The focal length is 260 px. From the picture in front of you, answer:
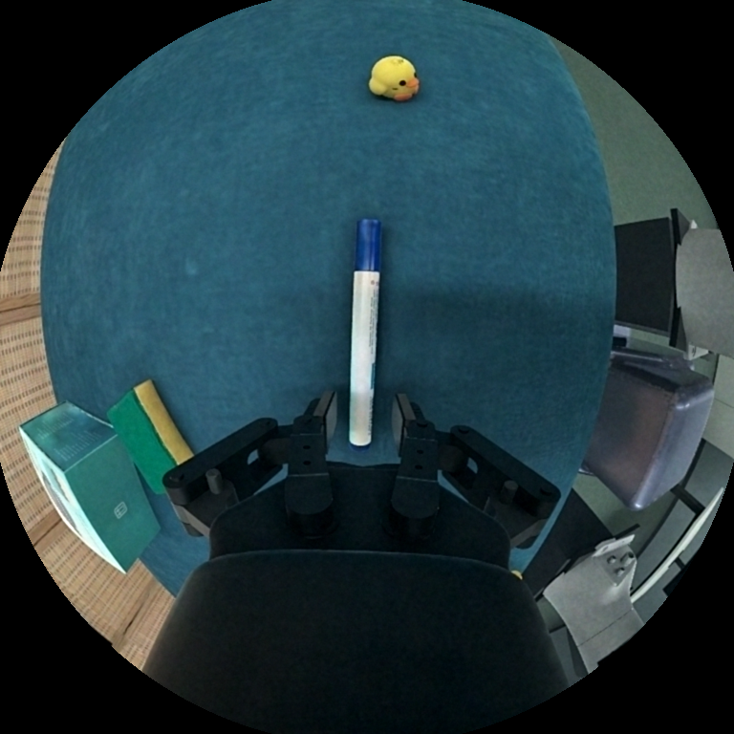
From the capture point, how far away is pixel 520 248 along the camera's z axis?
0.463 ft

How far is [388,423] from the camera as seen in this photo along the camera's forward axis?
17.4cm

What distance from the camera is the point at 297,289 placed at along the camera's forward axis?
15.1 centimetres

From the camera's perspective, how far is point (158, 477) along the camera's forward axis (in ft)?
0.547

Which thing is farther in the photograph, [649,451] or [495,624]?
[649,451]

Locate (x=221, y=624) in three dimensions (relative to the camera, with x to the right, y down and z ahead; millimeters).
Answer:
(-16, 28, 15)

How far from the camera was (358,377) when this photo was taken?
0.151 m

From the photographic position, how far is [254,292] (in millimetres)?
152

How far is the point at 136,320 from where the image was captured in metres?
0.156

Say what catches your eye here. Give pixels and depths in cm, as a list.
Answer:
- yellow duck (390,82): 9.4 cm

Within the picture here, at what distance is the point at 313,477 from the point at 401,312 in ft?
0.377

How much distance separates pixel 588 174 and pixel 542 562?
0.559 metres

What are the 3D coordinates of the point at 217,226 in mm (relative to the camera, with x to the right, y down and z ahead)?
(-102, -95, 139)

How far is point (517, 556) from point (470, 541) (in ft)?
0.994

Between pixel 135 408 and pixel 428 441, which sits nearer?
pixel 428 441

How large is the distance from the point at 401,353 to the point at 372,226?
0.078 meters

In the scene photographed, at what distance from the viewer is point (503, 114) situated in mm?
111

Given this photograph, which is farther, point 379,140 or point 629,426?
point 629,426
